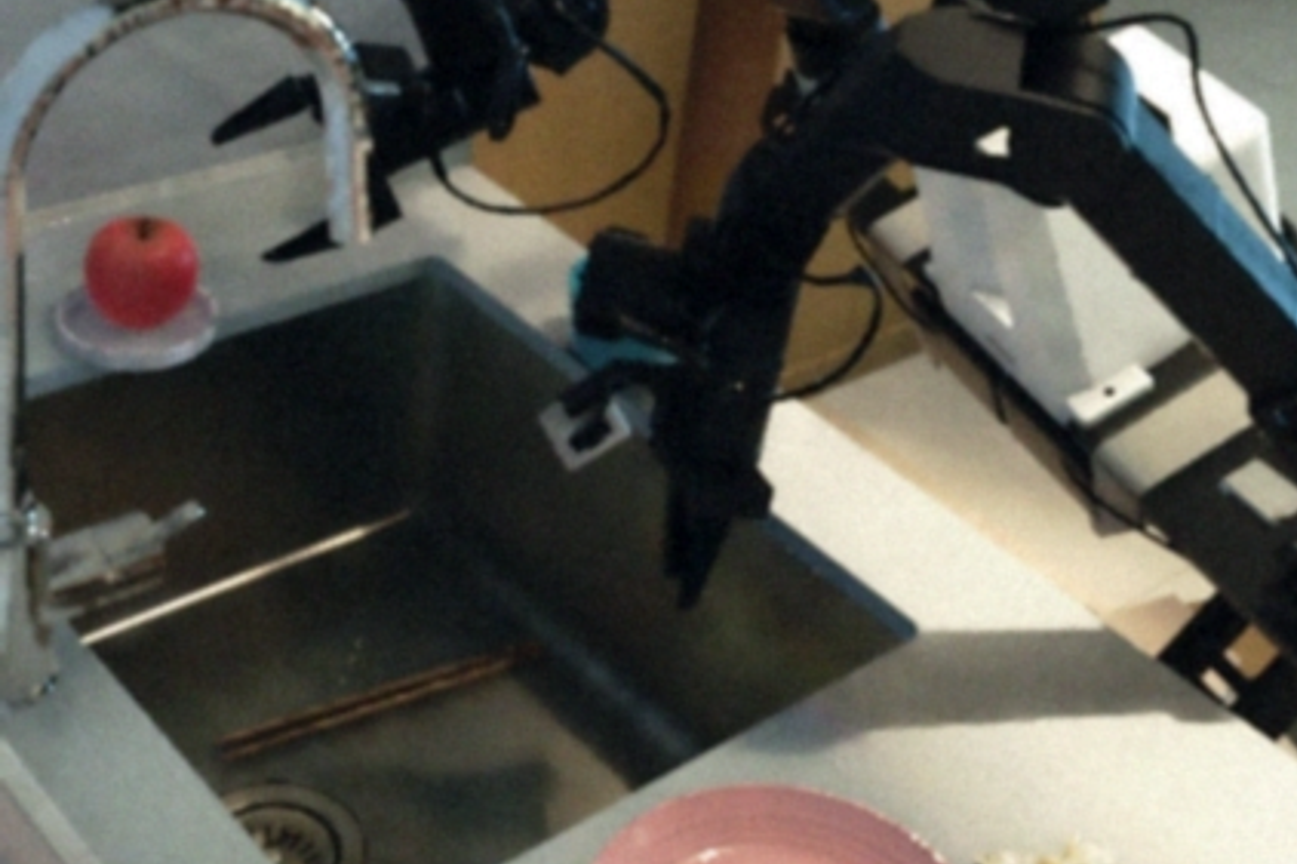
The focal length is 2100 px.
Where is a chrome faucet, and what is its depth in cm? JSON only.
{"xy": [139, 536], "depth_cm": 109.0}
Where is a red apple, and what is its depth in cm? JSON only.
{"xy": [121, 278], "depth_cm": 134.8}
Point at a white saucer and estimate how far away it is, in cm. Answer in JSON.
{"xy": [192, 339], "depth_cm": 138.6}
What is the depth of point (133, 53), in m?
1.424
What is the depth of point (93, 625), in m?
1.431
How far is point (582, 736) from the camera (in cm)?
141.7
